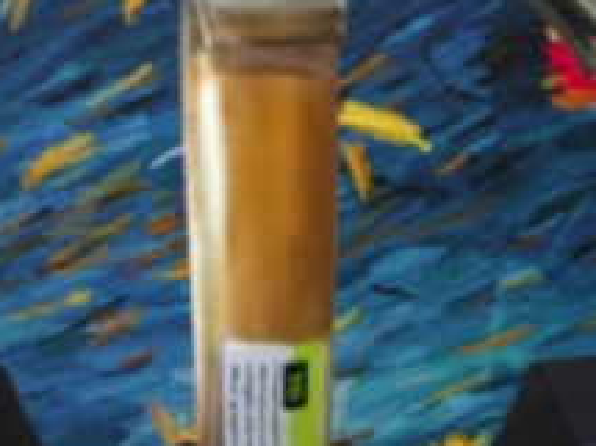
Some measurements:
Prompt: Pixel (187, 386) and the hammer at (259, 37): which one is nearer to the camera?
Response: the hammer at (259, 37)

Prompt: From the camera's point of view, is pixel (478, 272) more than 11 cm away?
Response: yes

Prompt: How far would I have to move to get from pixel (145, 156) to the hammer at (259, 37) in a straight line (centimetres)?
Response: 12.0 cm

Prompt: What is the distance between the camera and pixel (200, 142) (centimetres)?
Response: 12.6 cm

